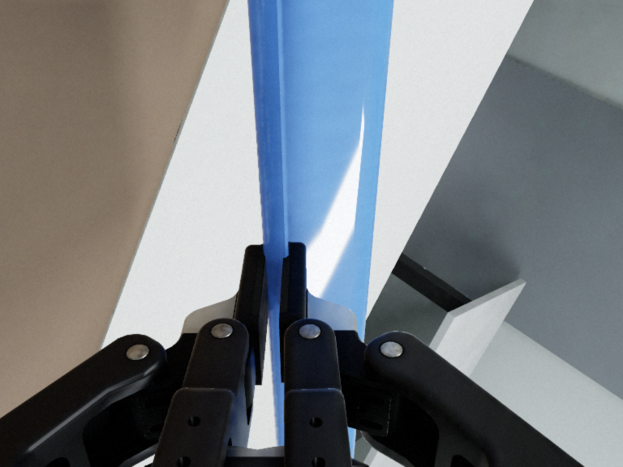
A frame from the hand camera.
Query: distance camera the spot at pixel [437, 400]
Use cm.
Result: 12.6 cm
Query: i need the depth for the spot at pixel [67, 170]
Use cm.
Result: 48.8 cm
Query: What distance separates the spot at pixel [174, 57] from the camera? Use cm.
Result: 50.7 cm
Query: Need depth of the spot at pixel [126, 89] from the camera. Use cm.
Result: 48.8 cm
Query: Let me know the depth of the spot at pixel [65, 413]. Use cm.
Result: 12.4 cm
